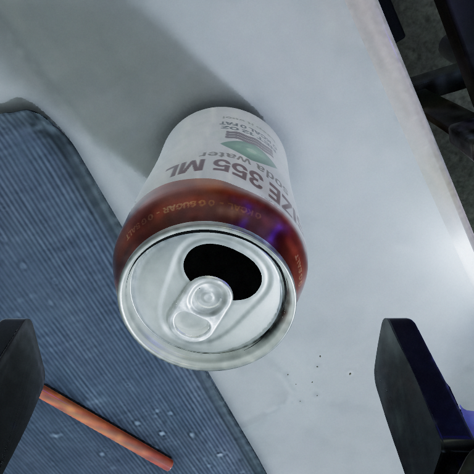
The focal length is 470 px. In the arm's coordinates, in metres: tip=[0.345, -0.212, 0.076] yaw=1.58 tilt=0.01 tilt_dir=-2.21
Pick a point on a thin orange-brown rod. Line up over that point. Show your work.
Thin orange-brown rod: at (47, 395)
Where the gripper would land: (212, 284)
Offset right in the picture ≈ -0.123 m
Offset up in the picture ≈ -0.165 m
Picture right, in the arm's axes = (cos(yaw), sin(yaw)) = (cos(1.58), sin(1.58)) = (-0.009, 1.000)
Picture up, in the arm's axes = (-sin(yaw), cos(yaw)) = (-1.000, -0.009)
Move = offset right × picture right + offset up × picture up = -0.123 × (-0.009, 1.000) + (-0.165) × (-1.000, -0.009) = (0.166, -0.122) m
New position = tip + move = (0.345, -0.212) + (0.166, -0.122) = (0.511, -0.334) m
Distance to move = √(0.166² + (-0.122)²) = 0.206 m
Lined up before the move (within 0.02 m)? 0.206 ≥ 0.02, so no
